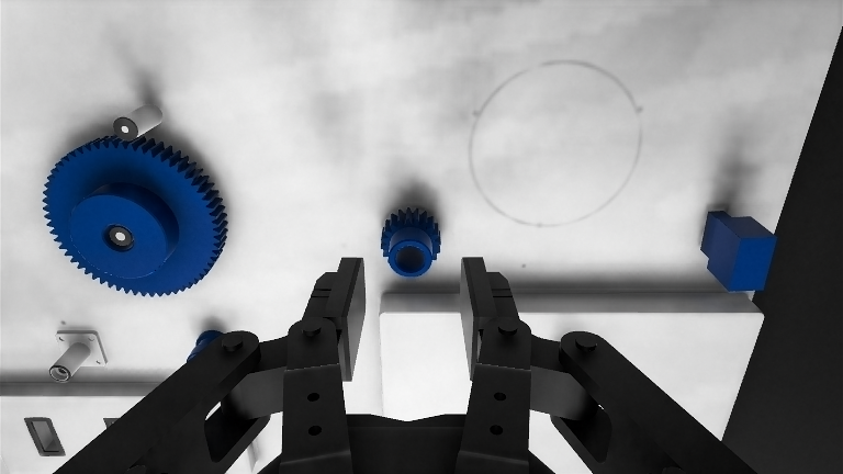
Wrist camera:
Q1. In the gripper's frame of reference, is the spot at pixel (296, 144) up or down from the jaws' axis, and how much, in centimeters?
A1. It's 3.9 cm up.

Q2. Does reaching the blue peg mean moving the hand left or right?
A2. right

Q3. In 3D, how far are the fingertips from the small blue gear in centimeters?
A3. About 2.6 cm from the small blue gear.

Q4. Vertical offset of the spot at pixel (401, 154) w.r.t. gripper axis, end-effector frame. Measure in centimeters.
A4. I'd say 3.5 cm up.

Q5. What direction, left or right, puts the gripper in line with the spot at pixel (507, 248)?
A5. That's right.

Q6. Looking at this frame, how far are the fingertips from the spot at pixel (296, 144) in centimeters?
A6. Close to 6.8 cm.

